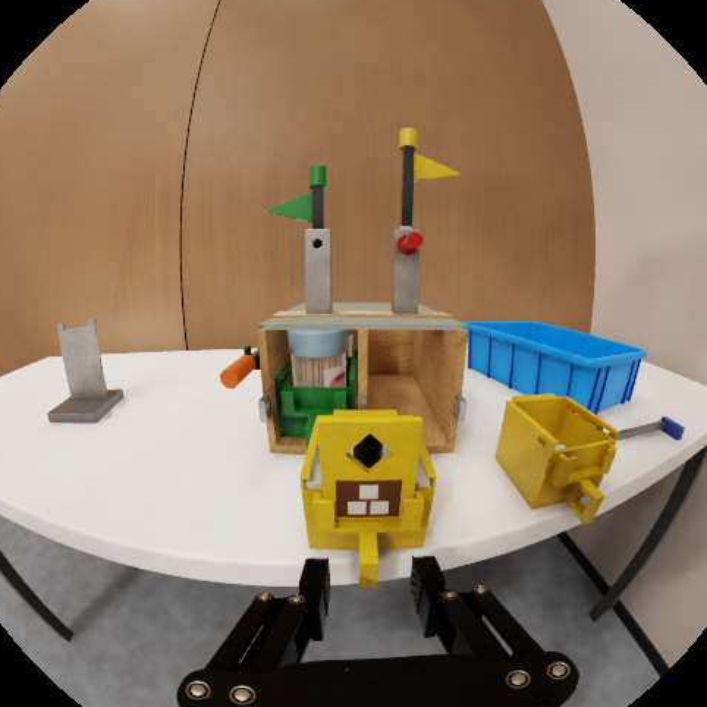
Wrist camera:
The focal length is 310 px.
1. Can you tell how far the yellow flag at 412,167 is from the camera?
about 0.216 m
2. For this image, determine the depth of the yellow bin at 569,421.
about 0.191 m
3. Is the camera more than 0.13 m away from the green flag at 310,204? Return a boolean.
true
4. Give me the direct distance from the yellow card at 342,478 to the green flag at 310,204.
about 0.206 m
5. Compare the depth of the spot at 110,517 and the stand at 84,351. Which is farther?
the stand at 84,351
